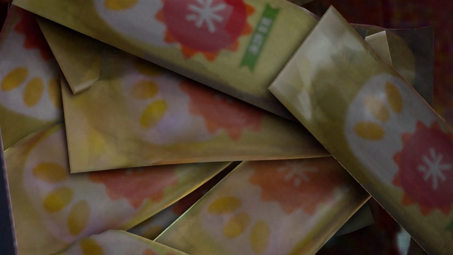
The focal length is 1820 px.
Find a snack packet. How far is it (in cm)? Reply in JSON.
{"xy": [322, 97], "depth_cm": 57.4}
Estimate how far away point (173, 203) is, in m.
0.608
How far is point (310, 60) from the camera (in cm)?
57.4
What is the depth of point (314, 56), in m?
0.575
